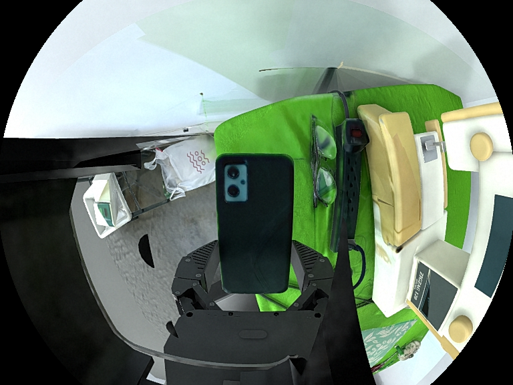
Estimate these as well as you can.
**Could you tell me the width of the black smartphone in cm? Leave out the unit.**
8.4

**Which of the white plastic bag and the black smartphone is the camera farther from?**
white plastic bag

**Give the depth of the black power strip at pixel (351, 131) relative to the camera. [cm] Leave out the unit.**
24.8

